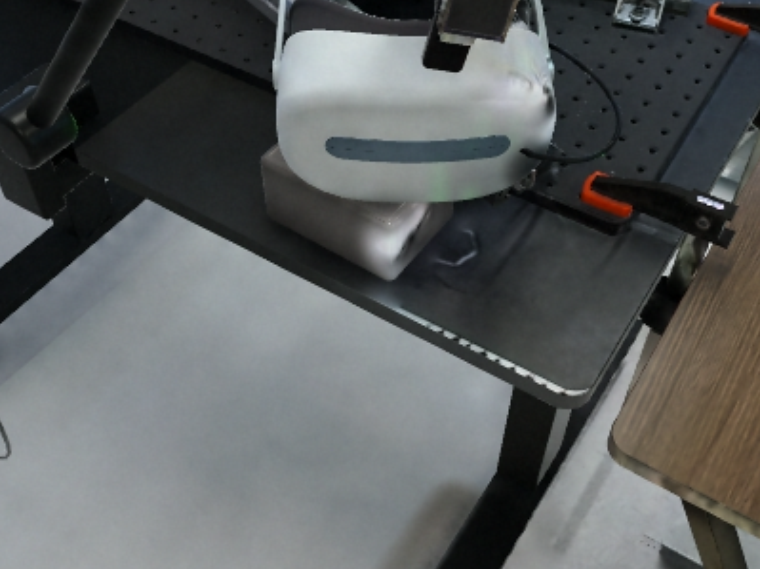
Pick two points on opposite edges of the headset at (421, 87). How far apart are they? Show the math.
Physical span ≈ 16.4 cm
Opposite edges: (274, 89), (551, 86)
Apparent span = √((551 - 274)² + (89 - 86)²) = 277 px
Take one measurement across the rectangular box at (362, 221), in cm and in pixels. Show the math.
Physical span ≈ 11.8 cm
Opposite edges: (265, 189), (426, 243)
Apparent span = √((426 - 265)² + (243 - 189)²) = 170 px
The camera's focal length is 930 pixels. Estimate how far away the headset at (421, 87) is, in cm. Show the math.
Depth = focal length × physical span / apparent span = 930 × 16.4 / 277 = 55.1 cm
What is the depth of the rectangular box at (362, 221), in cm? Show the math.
Depth = focal length × physical span / apparent span = 930 × 11.8 / 170 = 64.6 cm
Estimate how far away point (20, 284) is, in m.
1.40
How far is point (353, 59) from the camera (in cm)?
53.6
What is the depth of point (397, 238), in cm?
60.4
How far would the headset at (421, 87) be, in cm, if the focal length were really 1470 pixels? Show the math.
Depth = focal length × physical span / apparent span = 1470 × 16.4 / 277 = 87.0 cm
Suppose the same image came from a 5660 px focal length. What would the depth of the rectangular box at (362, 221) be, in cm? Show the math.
Depth = focal length × physical span / apparent span = 5660 × 11.8 / 170 = 392.9 cm
